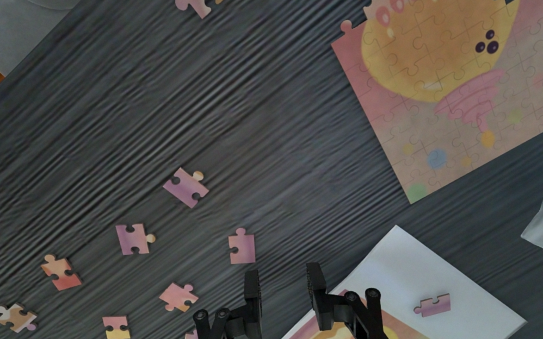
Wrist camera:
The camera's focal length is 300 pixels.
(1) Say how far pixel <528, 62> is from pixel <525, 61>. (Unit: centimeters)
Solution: The distance is about 0.2 centimeters.
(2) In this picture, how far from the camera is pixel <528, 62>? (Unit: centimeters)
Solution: It's roughly 15.6 centimeters from the lens.
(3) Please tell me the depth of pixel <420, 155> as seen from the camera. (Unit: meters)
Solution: I'd say 0.171 meters.
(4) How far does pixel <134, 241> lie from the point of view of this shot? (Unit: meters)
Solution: I'd estimate 0.178 meters.
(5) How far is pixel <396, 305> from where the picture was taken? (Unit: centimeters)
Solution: Close to 21.3 centimeters.
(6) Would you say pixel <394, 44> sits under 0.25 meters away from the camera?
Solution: yes
